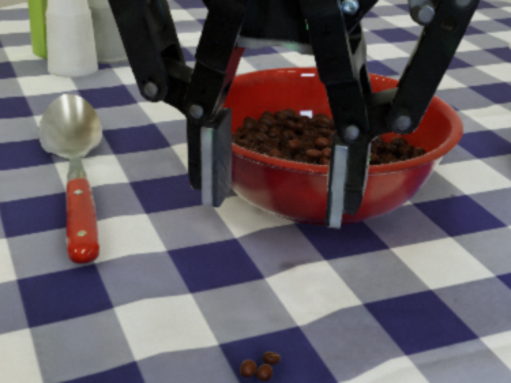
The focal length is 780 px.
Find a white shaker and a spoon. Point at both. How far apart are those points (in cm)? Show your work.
White shaker: pixel (72, 8), depth ≈ 64.4 cm
Spoon: pixel (83, 130), depth ≈ 55.0 cm
Difference in the image plane ≈ 11.4 cm
Depth difference = 64.4 - 55.0 = 9.4 cm
Straight-line distance = √(difference in the image plane² + depth difference²) = √(11.4² + 9.4²) = 14.8 cm
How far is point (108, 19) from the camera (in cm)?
68.3
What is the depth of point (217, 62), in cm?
27.9
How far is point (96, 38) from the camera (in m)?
0.692
